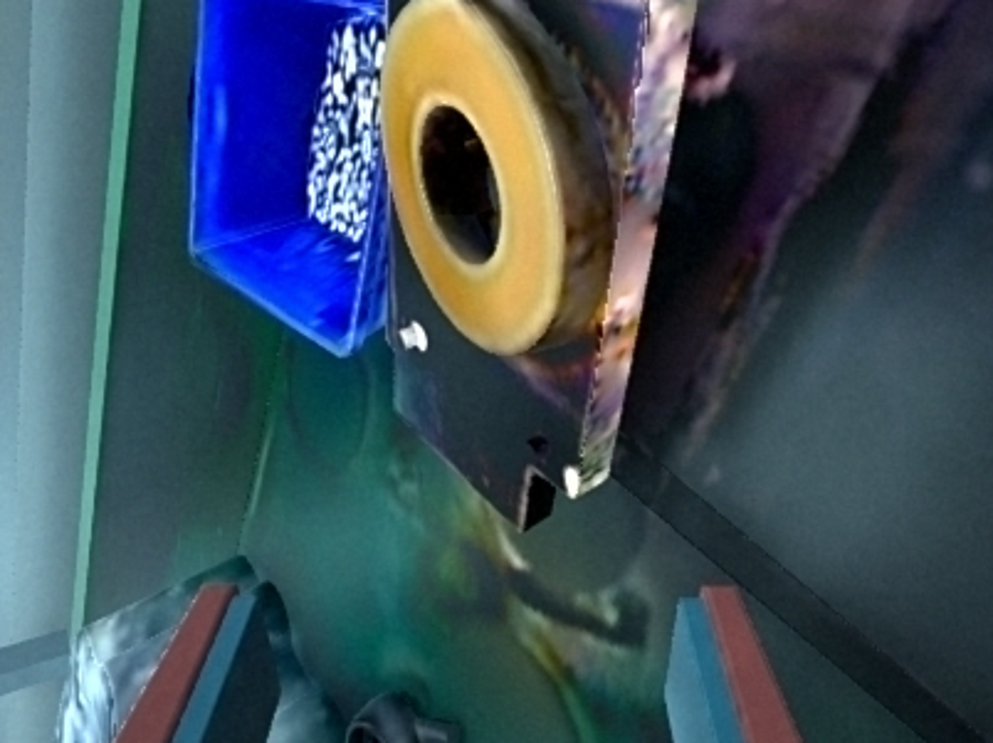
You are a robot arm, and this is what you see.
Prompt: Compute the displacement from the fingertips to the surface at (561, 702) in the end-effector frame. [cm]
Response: 2 cm right, 15 cm down and 9 cm forward.

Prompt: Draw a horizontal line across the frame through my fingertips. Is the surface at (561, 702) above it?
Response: No.

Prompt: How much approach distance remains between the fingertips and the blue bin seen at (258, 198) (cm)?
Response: 25 cm.

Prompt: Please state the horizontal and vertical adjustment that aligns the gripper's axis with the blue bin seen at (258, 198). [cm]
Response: 11 cm left and 3 cm down.

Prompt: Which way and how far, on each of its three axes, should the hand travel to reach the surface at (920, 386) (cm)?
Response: 8 cm right, 1 cm up and 5 cm forward.

